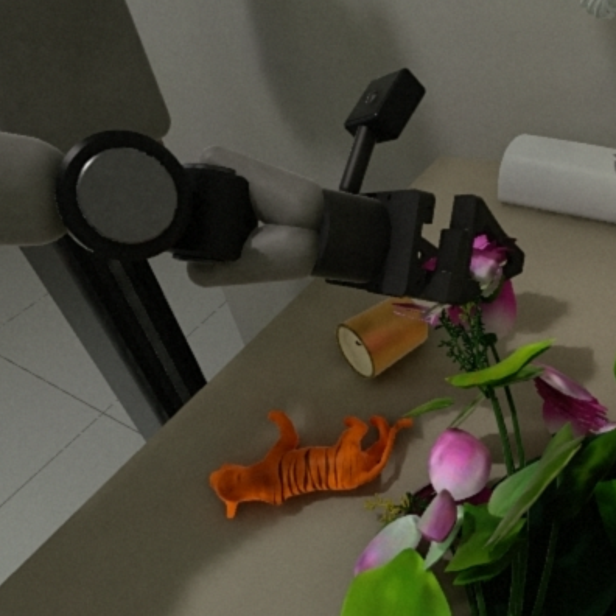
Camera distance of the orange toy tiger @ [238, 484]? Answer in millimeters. Roughly 386 millimetres from the viewpoint.
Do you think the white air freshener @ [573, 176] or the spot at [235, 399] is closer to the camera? That's the spot at [235, 399].
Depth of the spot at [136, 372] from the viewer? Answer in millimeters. It's about 820 millimetres away.
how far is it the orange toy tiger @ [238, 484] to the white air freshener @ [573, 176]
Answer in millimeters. Best guess: 448 millimetres.
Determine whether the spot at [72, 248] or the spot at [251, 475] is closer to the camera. The spot at [251, 475] is closer to the camera.
